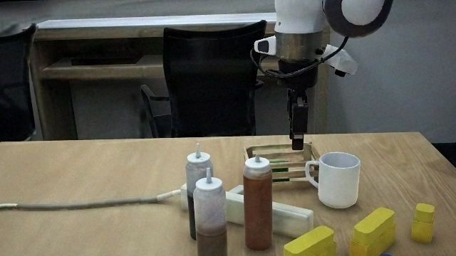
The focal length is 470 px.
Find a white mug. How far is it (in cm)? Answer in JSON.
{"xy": [333, 182], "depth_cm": 88.2}
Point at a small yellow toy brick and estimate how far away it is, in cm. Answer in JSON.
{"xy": [421, 216], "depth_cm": 78.0}
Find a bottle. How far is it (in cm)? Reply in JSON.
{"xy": [203, 203], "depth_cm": 67.8}
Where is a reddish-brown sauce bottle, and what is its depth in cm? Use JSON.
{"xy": [263, 226], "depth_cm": 76.8}
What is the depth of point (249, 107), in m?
2.069
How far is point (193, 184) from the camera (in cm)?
77.8
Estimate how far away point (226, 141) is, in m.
1.262
